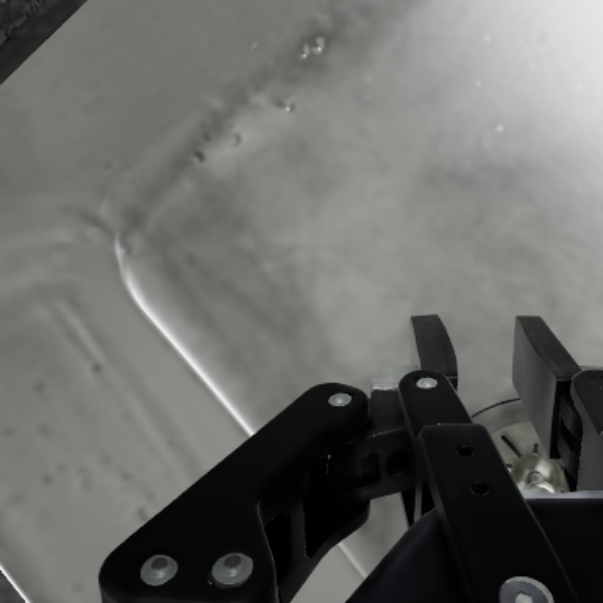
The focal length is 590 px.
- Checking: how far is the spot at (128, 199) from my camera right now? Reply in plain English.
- The spot at (128, 199) has a depth from the camera of 11.6 inches.
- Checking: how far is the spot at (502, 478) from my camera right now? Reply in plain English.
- The spot at (502, 478) has a depth from the camera of 3.5 inches.
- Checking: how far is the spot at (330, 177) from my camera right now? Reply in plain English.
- The spot at (330, 177) has a depth from the camera of 11.0 inches.
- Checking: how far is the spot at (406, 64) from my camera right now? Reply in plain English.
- The spot at (406, 64) has a depth from the camera of 9.9 inches.
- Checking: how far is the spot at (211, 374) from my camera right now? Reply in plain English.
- The spot at (211, 374) has a depth from the camera of 12.7 inches.
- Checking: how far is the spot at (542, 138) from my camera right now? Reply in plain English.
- The spot at (542, 138) has a depth from the camera of 9.9 inches.
